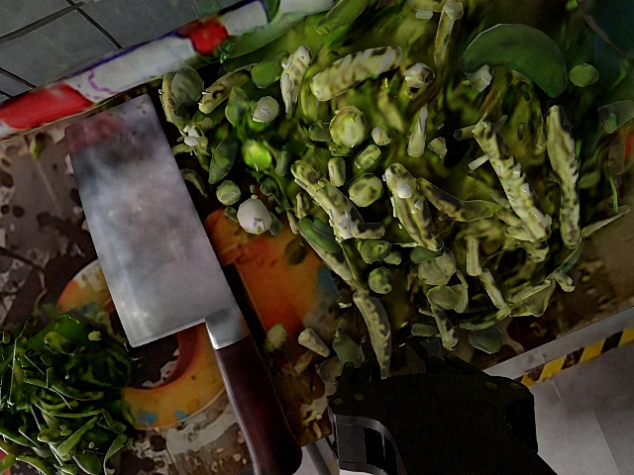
From the viewpoint, the round vegetable slice at (262, 220) is farther than point (337, 154) by approximately 3.2 centimetres.
From the viewpoint, point (348, 331) is farther than point (472, 164) by approximately 5.1 centimetres.
Seen from the camera, the cleaver at (124, 146) lies at a depth of 20.7 centimetres.
Along the camera's viewing axis, the tapered vegetable chunk at (309, 334) is 20.4 centimetres out.
